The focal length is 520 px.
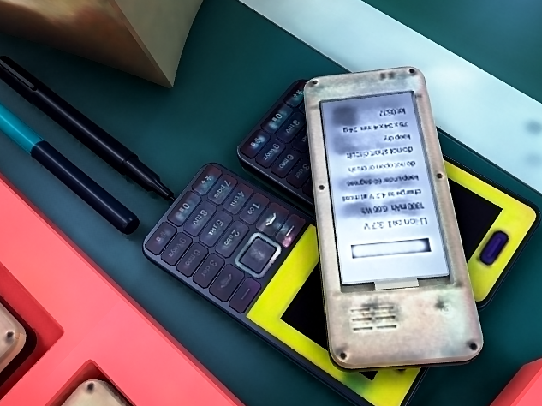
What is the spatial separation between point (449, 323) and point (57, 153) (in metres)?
0.178

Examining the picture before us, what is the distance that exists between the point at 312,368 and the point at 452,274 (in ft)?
0.186

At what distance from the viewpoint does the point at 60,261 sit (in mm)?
187

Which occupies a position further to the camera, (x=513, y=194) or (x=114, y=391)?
(x=513, y=194)

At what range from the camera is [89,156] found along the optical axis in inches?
9.43

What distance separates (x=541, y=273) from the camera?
0.641 feet

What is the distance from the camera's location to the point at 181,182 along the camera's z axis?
228mm

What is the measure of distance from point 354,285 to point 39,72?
0.645 ft

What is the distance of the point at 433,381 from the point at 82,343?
12.3 cm

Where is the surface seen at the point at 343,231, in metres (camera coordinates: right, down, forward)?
(0.025, 0.010, 0.181)

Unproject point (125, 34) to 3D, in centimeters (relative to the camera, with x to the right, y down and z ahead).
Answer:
(-5.9, -6.8, 20.7)

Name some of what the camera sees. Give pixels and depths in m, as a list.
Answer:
- teal navy marker (0, 114): 0.242 m
- beige backed phone (366, 334): 0.164 m
- black pen (74, 121): 0.234 m

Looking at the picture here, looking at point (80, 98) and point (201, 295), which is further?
point (80, 98)

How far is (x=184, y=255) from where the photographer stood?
0.198 metres

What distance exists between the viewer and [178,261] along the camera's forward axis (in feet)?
0.649

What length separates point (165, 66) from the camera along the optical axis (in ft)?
0.772

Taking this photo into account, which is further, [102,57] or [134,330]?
[102,57]

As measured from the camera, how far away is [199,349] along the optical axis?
0.197 m
